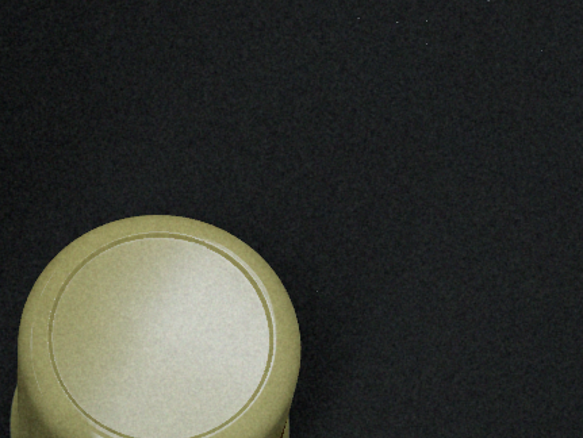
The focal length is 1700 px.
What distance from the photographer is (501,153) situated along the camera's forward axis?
64.6 cm

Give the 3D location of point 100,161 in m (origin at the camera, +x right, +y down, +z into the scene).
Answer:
(-0.070, -0.021, 0.626)

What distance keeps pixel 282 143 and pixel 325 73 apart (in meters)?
0.04

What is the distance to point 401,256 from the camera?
2.046ft

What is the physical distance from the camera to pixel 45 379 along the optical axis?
0.50m

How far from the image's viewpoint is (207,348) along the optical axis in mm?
508

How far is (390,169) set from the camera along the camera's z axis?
63.8 centimetres

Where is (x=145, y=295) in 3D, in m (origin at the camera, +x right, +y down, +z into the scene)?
(-0.044, 0.023, 0.512)

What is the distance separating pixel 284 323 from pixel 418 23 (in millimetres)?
194

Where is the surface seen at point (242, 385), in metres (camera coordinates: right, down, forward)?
(-0.014, 0.050, 0.504)

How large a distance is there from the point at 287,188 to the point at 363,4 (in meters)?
0.09

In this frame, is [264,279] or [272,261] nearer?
[264,279]

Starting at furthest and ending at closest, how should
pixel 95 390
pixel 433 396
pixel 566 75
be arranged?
pixel 566 75 → pixel 433 396 → pixel 95 390

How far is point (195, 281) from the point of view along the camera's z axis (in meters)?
0.52

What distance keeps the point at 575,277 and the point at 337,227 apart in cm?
8.9

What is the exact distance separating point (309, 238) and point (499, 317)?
0.244 feet

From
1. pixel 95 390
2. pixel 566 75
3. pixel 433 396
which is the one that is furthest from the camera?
pixel 566 75

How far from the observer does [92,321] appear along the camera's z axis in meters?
0.51

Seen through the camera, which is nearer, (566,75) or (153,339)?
(153,339)

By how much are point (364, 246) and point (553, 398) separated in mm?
87

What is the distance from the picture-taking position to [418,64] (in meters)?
0.66

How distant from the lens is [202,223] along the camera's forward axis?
526 millimetres

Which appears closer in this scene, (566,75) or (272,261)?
(272,261)
